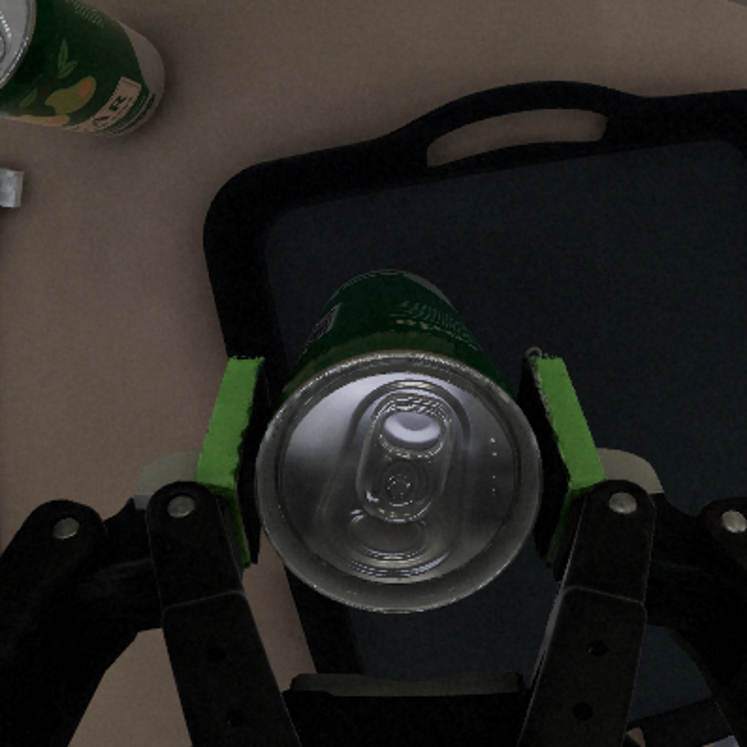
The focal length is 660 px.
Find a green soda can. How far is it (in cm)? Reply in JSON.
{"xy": [409, 493], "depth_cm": 11.6}
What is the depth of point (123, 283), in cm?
30.7
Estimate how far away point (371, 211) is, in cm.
29.7
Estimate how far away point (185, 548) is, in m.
0.090
